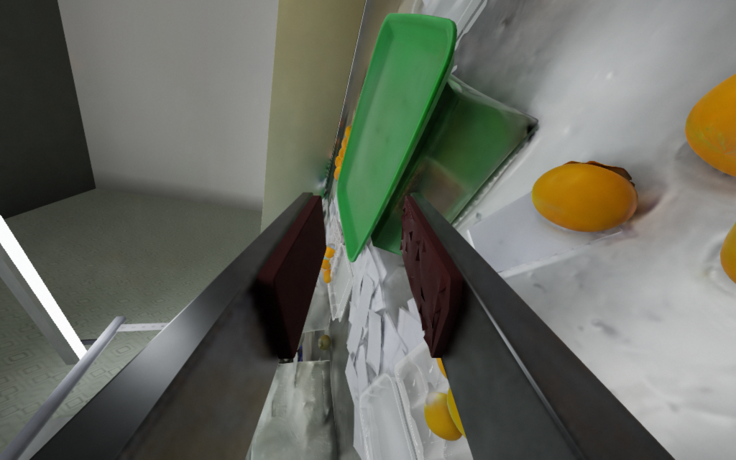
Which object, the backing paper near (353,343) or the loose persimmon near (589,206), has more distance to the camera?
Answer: the backing paper
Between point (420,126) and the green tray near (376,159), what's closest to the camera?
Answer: point (420,126)
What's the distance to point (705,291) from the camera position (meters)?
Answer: 0.118 m
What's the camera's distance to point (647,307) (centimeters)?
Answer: 13.6 cm
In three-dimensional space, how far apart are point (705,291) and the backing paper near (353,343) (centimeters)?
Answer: 55.0 cm
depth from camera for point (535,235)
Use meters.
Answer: 0.199 m
